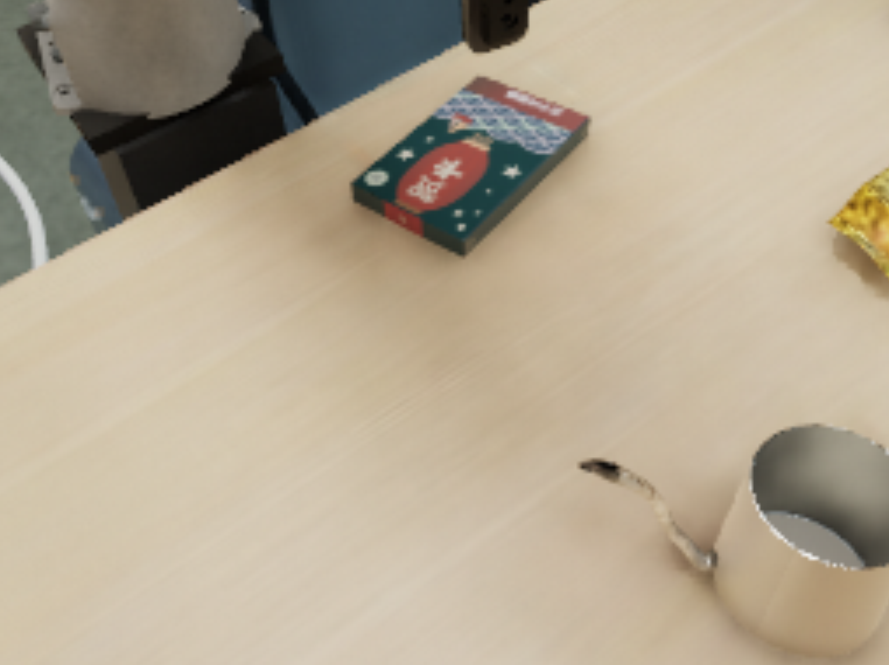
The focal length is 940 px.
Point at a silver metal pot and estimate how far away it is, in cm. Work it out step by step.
Location: (845, 533)
Endpoints: (714, 580), (854, 434)
Size in the image = √((854 − 714)² + (580 − 434)²) = 202 px
True size ≈ 9.2 cm
Depth = focal length × true size ÷ size in the image = 940 × 9.2 ÷ 202 = 42.8 cm
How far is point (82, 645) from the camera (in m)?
0.455
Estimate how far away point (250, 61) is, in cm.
76.1
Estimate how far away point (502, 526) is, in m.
0.468
